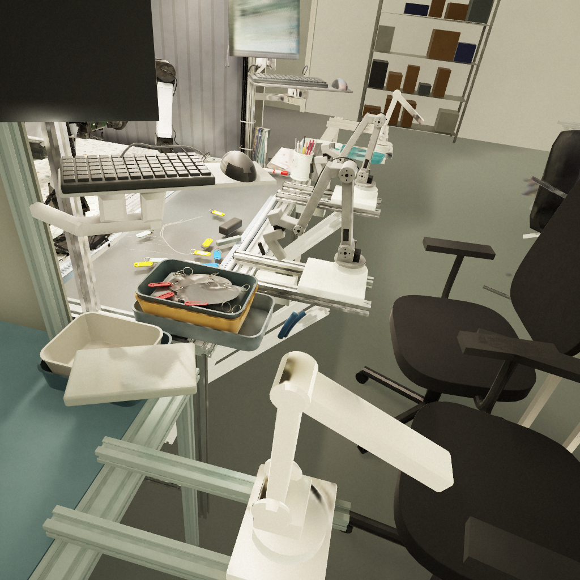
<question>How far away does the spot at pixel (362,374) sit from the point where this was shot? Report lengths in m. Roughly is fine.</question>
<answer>1.9 m.</answer>
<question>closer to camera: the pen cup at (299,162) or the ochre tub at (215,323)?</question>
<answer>The ochre tub.</answer>
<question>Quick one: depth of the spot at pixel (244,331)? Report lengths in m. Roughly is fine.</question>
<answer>1.0 m.</answer>
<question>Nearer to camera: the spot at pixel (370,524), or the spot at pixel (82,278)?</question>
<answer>The spot at pixel (82,278).</answer>
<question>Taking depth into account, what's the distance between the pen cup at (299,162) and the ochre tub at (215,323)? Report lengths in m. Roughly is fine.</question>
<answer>1.1 m.</answer>
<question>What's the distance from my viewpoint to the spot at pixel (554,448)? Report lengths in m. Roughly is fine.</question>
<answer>1.1 m.</answer>
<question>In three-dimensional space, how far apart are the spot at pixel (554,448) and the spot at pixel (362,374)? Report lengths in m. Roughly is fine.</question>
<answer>0.8 m.</answer>
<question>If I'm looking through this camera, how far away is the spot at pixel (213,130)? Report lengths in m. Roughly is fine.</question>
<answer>1.9 m.</answer>
